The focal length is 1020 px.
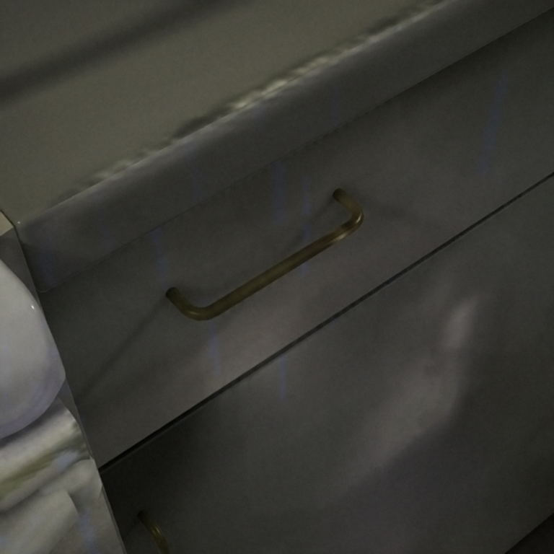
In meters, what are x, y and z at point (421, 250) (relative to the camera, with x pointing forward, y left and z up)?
(0.612, -0.087, 0.016)

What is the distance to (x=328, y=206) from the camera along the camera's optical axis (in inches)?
20.45

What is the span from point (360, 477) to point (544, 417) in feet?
0.870

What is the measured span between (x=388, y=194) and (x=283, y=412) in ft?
0.517

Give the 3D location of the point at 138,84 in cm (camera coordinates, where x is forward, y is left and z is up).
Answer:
(40.6, 5.5, 7.7)

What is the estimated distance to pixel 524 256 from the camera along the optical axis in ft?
2.324

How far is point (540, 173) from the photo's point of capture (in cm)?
65.0

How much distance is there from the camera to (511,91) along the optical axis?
0.566 m

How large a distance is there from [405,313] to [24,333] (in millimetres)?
356

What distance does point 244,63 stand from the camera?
0.412m

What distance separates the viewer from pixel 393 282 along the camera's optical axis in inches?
24.17

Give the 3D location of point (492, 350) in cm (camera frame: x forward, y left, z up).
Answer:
(77.1, -16.3, -5.6)

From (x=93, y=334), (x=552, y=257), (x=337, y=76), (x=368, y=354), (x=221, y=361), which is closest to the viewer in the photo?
(x=337, y=76)

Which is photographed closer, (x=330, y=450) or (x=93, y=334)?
(x=93, y=334)

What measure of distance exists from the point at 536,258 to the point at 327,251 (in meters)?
0.238

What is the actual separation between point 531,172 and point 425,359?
15.1 centimetres

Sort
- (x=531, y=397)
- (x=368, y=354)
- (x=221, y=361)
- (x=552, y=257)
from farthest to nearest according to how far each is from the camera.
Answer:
1. (x=531, y=397)
2. (x=552, y=257)
3. (x=368, y=354)
4. (x=221, y=361)

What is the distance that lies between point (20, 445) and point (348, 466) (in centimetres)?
42.0

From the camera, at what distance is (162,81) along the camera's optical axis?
0.406 m

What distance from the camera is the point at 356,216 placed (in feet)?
1.645

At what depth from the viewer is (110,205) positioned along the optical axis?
1.251 ft

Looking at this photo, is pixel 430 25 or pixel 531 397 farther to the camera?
pixel 531 397

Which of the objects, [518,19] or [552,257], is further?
[552,257]
